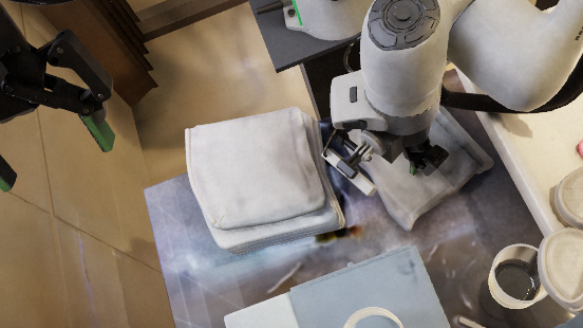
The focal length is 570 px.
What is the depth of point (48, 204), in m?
1.05
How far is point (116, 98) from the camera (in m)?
1.72
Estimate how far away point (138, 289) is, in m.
1.32
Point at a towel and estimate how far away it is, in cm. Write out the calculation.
Location: (276, 172)
Edge pixels: (190, 183), (313, 159)
Span in pixels = √((313 - 190)² + (183 - 159)²) = 125 px
Real span ≈ 18.0 cm
Depth = focal length × real span / span in pixels = 570 × 18.0 / 125 = 82.1 cm
